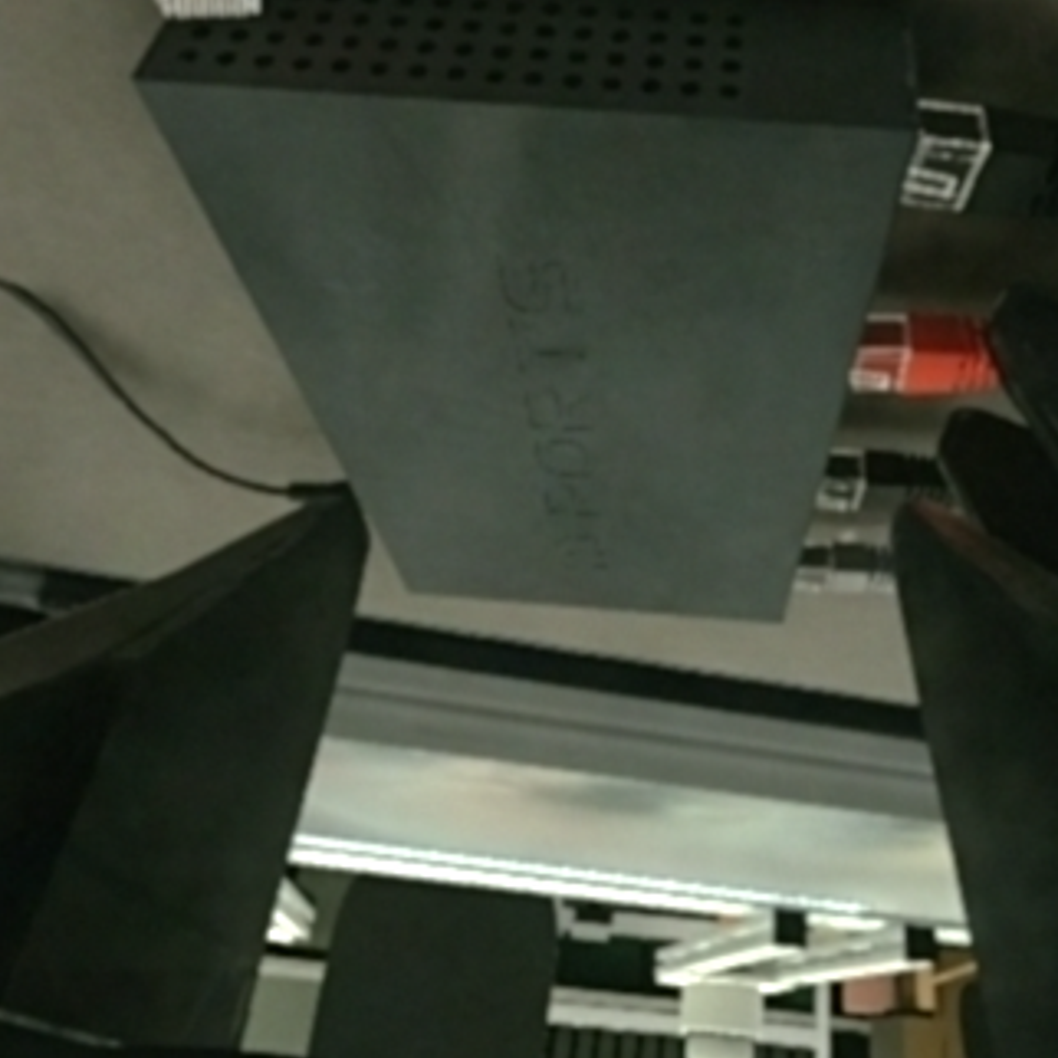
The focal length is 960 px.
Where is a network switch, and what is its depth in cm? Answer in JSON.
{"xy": [648, 343], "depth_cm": 15.7}
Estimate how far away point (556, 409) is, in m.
0.175
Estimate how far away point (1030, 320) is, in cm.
15.7
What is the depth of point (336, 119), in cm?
12.4
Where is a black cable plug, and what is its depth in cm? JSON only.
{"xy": [977, 159], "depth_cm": 13.0}
